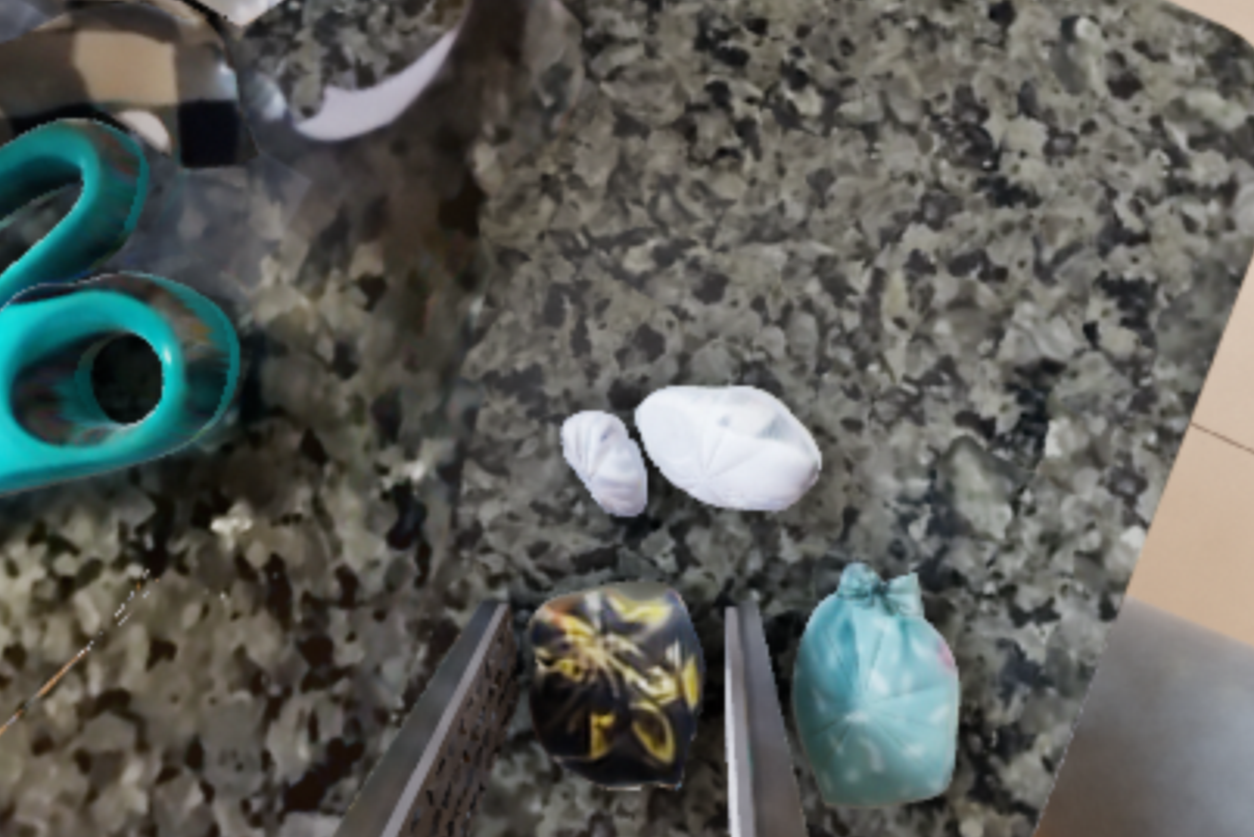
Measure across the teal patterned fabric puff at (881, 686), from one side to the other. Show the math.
Physical span ≈ 3.2 cm
Edge pixels: (794, 686), (957, 686)
Span in the image = 957 - 794 = 163 px
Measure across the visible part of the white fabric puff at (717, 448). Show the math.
Physical span ≈ 3.7 cm
Edge pixels: (647, 448), (818, 448)
Span in the image = 818 - 647 = 171 px
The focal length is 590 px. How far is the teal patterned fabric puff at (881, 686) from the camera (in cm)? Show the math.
Depth = focal length * physical span / span in the image = 590 * 3.2 / 163 = 11.6 cm
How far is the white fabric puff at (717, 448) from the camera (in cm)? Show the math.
Depth = focal length * physical span / span in the image = 590 * 3.7 / 171 = 12.8 cm
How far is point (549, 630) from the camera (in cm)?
12.2
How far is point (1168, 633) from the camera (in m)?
0.34
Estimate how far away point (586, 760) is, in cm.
12.7
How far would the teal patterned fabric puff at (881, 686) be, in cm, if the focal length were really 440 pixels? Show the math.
Depth = focal length * physical span / span in the image = 440 * 3.2 / 163 = 8.6 cm
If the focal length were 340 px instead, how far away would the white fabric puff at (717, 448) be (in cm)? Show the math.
Depth = focal length * physical span / span in the image = 340 * 3.7 / 171 = 7.4 cm
